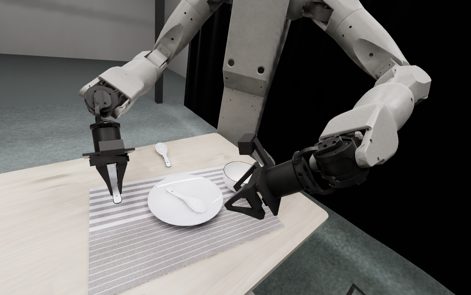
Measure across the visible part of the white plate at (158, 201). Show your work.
Physical size ≈ 20.0 cm
Opposite edges: (147, 200), (223, 200)
Size in the image = 223 - 147 = 76 px
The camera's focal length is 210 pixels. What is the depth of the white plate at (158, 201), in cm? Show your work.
Depth = focal length · physical size / size in the image = 210 · 20.0 / 76 = 55.3 cm
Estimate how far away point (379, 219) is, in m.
1.10
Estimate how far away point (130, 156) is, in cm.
72.2
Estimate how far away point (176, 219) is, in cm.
51.6
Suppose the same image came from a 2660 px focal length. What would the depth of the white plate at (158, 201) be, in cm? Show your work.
Depth = focal length · physical size / size in the image = 2660 · 20.0 / 76 = 700.0 cm
